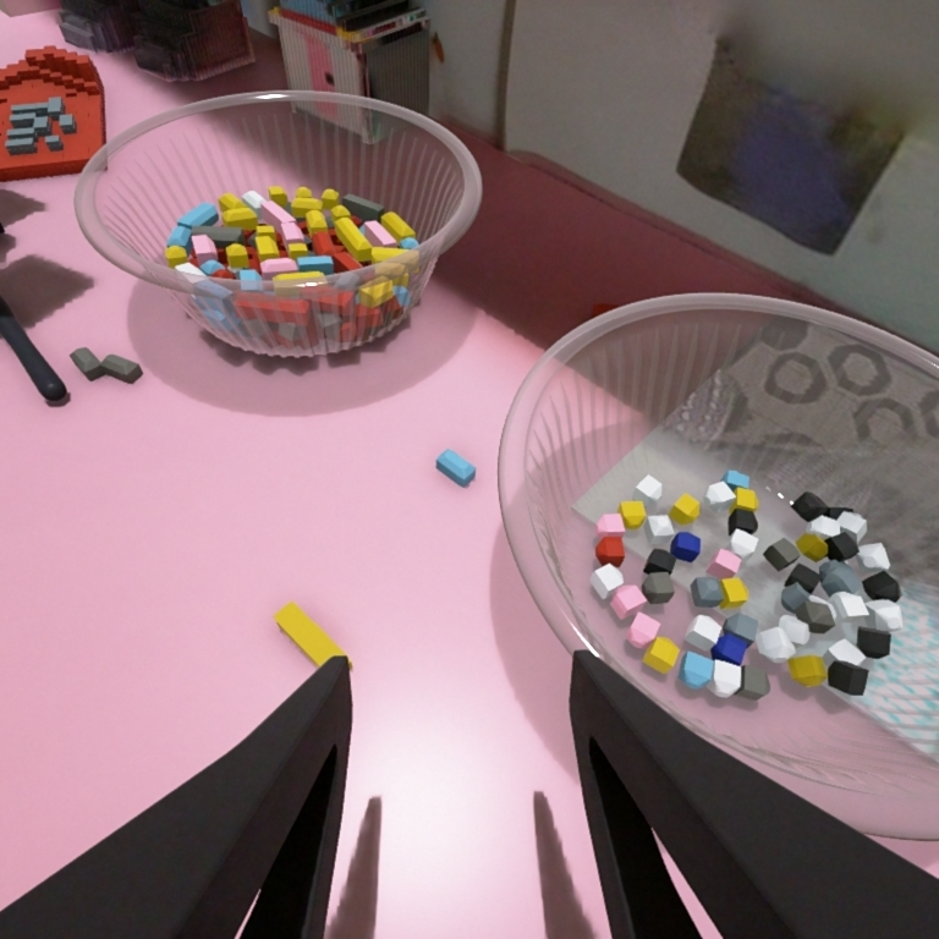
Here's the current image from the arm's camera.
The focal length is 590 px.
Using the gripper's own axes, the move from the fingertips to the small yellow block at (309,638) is 4.6 cm left, 4.2 cm down and 6.6 cm forward.
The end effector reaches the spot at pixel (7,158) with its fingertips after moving 25.5 cm left, 11.2 cm up and 31.2 cm forward.
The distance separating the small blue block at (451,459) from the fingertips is 12.6 cm.
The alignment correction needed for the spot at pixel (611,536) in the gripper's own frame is 5.5 cm right and 2.4 cm down.
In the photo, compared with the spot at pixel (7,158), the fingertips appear lower.
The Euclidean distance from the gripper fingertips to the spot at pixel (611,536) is 11.2 cm.
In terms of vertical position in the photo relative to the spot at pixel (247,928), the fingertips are further up.
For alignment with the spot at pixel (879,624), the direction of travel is right.
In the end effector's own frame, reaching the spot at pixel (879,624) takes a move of 13.4 cm right, 4.0 cm down and 6.3 cm forward.
